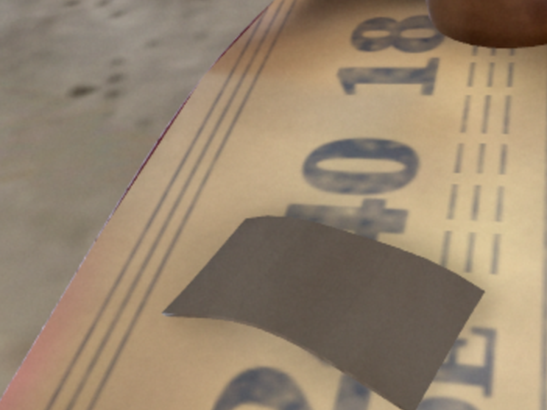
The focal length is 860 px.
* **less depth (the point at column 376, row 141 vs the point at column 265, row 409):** the point at column 265, row 409
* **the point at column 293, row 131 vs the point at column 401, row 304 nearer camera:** the point at column 401, row 304
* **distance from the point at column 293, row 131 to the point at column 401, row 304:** 89 millimeters
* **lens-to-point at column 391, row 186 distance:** 241 millimeters
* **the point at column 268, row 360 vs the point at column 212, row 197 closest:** the point at column 268, row 360
